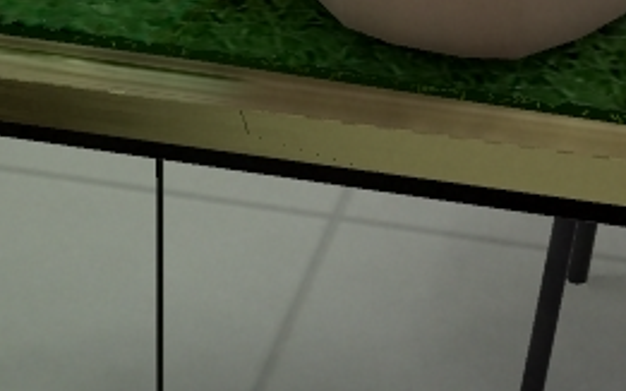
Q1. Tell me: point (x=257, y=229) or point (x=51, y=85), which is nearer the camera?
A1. That would be point (x=51, y=85).

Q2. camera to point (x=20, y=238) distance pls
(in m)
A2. It's 2.90 m away.

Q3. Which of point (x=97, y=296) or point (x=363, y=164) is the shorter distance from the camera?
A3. Going with point (x=363, y=164).

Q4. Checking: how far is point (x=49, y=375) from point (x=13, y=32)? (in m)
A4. Around 1.07 m, point to point.

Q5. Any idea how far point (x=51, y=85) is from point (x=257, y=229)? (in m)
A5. That's roughly 1.27 m.

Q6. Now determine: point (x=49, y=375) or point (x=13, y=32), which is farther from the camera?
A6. That would be point (x=49, y=375).

